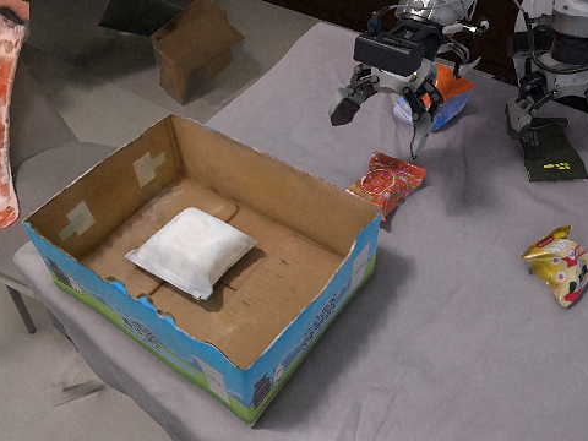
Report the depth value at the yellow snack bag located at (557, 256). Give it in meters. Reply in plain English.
It's about 0.715 meters away.
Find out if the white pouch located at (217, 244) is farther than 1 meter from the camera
No.
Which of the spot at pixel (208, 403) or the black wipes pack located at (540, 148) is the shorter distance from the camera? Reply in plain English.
The spot at pixel (208, 403) is closer to the camera.
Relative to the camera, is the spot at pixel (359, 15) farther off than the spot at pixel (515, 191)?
Yes.
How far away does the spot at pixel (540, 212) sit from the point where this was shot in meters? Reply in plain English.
0.810 meters from the camera.
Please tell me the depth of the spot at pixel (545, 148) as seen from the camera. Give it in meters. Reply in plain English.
0.878 meters, roughly.
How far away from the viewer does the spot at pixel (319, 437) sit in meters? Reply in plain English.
About 0.621 meters.
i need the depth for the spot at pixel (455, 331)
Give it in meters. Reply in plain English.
Around 0.703 meters.
